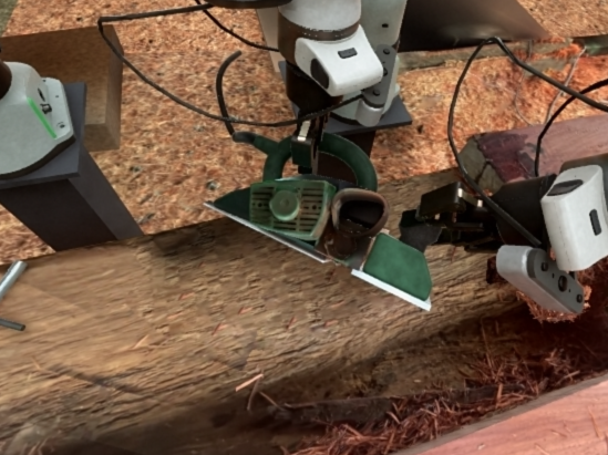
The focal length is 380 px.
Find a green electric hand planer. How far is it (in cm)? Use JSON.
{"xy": [343, 239], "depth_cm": 46.3}
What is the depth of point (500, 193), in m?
0.398
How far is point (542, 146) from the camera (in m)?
0.663
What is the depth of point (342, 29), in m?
0.384
